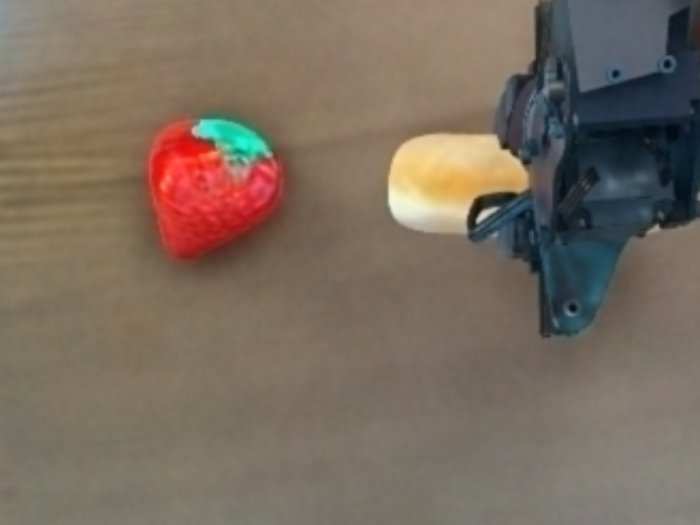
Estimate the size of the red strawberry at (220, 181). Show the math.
Actual span ≈ 4.0 cm
Endpoints: (153, 197), (281, 168)
Span in pixels = √((281 - 153)² + (197 - 168)²) = 131 px
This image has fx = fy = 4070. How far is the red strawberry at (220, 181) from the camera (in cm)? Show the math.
Distance from the camera = focal length · actual span / span in pixels = 4070 · 4.0 / 131 = 124.3 cm
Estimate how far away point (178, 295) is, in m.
1.29
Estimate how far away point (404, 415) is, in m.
1.28
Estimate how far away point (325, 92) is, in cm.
129.8
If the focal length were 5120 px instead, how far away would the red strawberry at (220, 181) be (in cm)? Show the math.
Distance from the camera = focal length · actual span / span in pixels = 5120 · 4.0 / 131 = 156.3 cm
